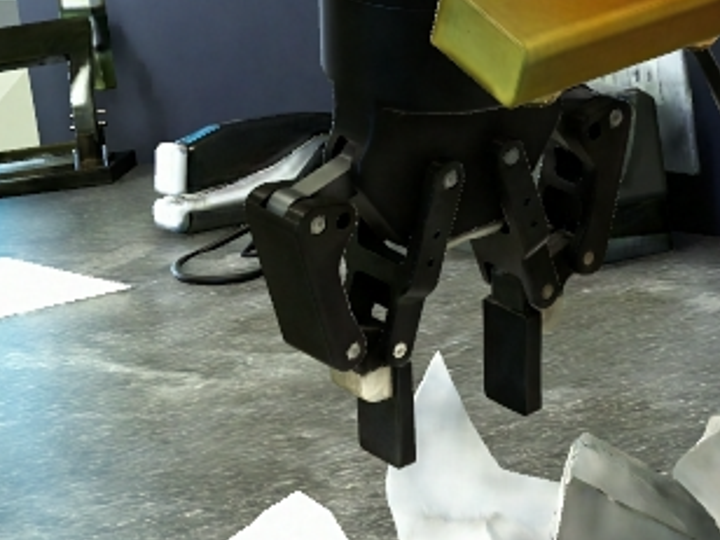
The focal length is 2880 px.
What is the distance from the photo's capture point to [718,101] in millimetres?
926

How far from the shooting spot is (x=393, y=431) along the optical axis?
913mm

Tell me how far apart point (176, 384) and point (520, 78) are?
779mm

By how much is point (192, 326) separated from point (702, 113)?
0.328m

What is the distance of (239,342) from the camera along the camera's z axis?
1617 millimetres

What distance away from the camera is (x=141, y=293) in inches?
71.76

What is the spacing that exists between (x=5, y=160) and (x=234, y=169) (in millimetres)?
440

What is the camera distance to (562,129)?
0.925 metres

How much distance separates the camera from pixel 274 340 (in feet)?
5.279

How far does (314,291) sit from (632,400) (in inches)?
19.68

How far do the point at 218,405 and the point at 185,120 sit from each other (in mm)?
935

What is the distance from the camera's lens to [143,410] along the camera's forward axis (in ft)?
4.840

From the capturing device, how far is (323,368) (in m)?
1.514

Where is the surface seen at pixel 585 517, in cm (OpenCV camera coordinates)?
(6.8, 7.4, 86.4)

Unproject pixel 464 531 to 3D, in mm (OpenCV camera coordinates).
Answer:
(34, 86, 945)

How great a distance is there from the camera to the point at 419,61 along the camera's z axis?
33.39 inches

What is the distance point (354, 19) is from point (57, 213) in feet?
4.597

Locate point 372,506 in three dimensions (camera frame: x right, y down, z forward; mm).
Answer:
(5, 100, 1220)
